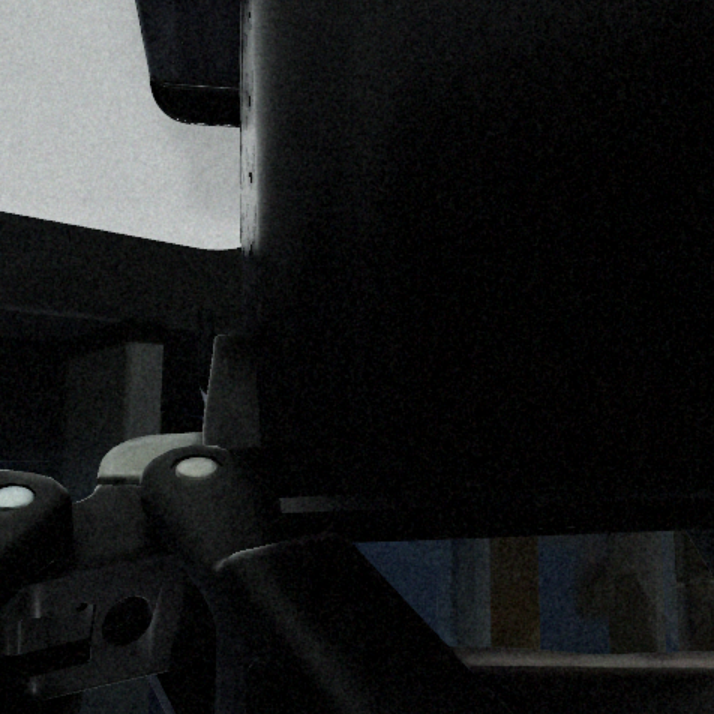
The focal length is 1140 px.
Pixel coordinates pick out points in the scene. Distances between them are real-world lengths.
For the log: distance between the point at column 54, row 669 and the point at column 348, row 66?
The distance is about 6.8 cm.

For the log: distance between the point at column 45, row 501 and the point at column 557, row 173?
The distance is about 6.1 cm.

For the log: distance between the point at column 216, row 597 and the point at column 107, row 459?
The distance is about 3.5 cm.

Where along the depth axis is the point at column 348, row 66, counting from the camera?
About 11.6 cm.

